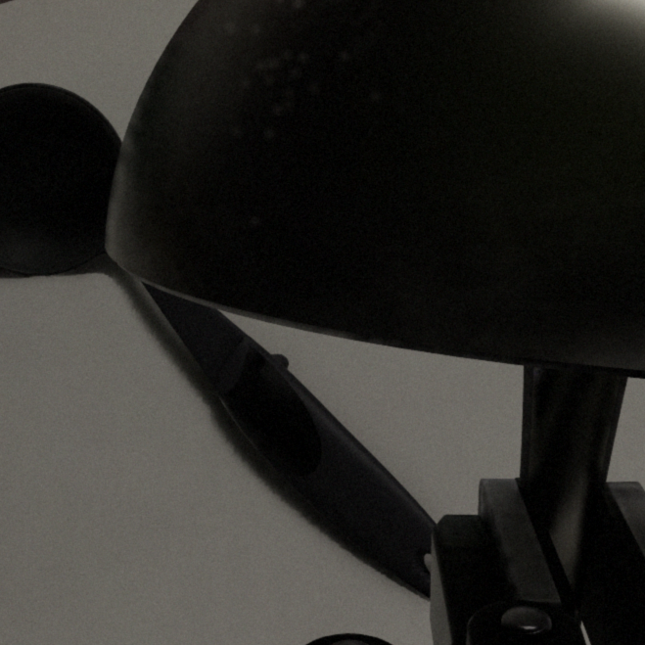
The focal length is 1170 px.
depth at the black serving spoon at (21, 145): 59 cm
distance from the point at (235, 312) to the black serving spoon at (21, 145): 55 cm
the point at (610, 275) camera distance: 5 cm
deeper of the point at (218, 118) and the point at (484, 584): the point at (484, 584)
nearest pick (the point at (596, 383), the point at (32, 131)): the point at (596, 383)
